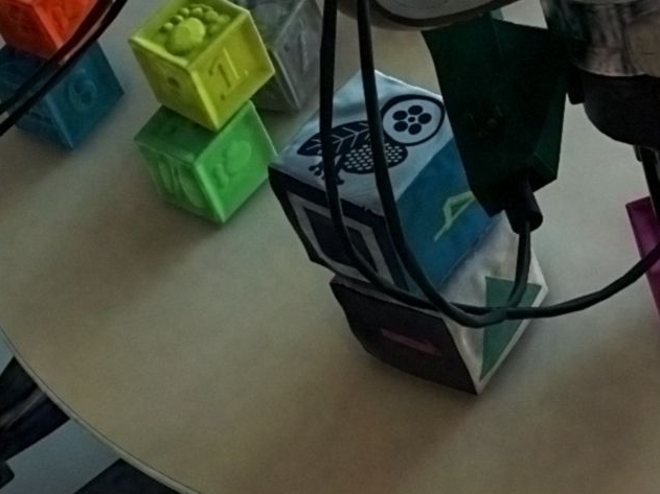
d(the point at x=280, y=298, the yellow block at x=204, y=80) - 0.13 metres
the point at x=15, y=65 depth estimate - 1.41 metres
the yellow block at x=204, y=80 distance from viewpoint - 1.31 metres
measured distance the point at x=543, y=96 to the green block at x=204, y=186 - 0.35 metres
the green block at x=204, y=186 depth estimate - 1.33 metres
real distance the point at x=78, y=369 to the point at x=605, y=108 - 0.40 metres
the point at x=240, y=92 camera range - 1.33 metres
